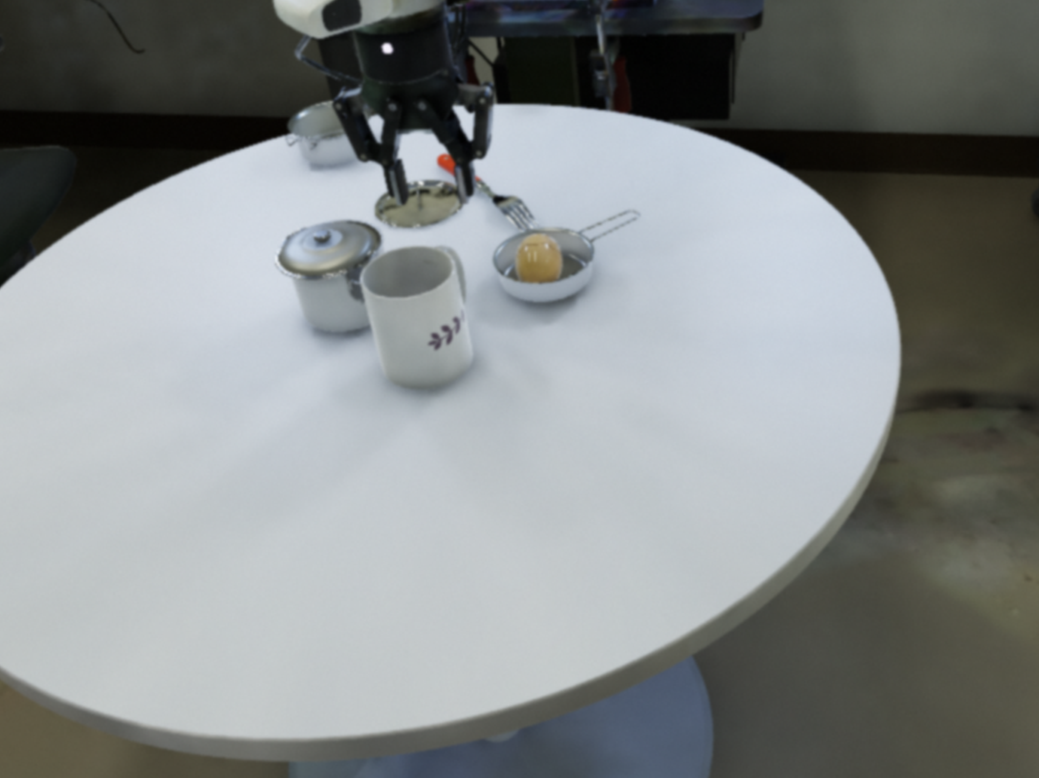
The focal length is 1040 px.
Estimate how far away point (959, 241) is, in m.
2.309
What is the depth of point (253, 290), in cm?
104.9
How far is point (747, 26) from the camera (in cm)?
125.0
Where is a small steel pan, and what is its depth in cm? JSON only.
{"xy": [578, 261], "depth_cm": 103.7}
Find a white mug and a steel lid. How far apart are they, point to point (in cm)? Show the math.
White mug: pixel (420, 342), depth ≈ 87.4 cm
Steel lid: pixel (326, 244), depth ≈ 94.9 cm
Offset in the image plane ≈ 13.7 cm
Depth offset = 94.9 - 87.4 = 7.5 cm
Distance = sqrt(offset in the image plane^2 + depth offset^2) = sqrt(13.7^2 + 7.5^2) = 15.6 cm
